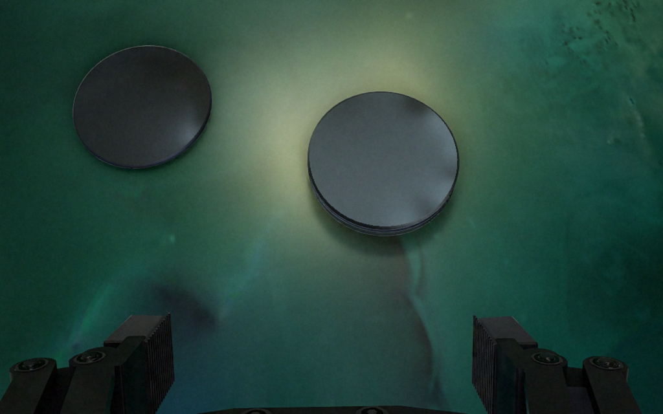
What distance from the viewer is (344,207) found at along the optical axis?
0.778ft

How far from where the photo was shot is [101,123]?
10.42 inches

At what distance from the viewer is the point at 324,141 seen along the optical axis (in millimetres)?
247

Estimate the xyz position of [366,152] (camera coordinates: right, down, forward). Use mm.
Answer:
(15, -23, 245)

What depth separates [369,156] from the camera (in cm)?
24.5

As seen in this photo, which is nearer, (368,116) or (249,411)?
(249,411)

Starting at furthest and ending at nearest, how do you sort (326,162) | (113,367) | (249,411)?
(326,162)
(113,367)
(249,411)

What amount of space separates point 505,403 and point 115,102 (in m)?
0.221

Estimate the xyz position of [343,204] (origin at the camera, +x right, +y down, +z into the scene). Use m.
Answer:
(0.005, -0.001, 0.238)

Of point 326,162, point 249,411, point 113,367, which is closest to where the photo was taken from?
point 249,411

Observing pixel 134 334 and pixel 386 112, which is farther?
pixel 386 112

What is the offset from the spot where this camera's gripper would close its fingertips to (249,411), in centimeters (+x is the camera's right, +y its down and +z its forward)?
(-1.0, -0.3, -5.6)

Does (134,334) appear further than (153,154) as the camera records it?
No

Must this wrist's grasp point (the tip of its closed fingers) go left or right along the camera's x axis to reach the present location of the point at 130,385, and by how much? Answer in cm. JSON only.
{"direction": "left", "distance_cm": 3.6}

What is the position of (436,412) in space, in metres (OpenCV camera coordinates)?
(0.015, 0.029, 0.083)

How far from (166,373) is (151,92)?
0.560ft

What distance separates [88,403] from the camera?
0.093 m

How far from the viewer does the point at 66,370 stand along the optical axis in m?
0.113

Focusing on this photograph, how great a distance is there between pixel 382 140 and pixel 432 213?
3.8cm

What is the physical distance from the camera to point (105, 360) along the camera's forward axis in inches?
4.29

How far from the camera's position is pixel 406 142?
0.810ft

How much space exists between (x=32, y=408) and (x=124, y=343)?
0.026 meters

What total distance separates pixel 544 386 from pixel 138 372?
0.249 feet

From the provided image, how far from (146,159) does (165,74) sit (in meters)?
0.044

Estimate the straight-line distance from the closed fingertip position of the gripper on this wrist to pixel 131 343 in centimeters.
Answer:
4.5

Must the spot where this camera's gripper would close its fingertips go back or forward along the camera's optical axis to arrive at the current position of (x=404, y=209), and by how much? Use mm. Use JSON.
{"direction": "forward", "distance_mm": 96}

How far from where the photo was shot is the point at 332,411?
0.084m
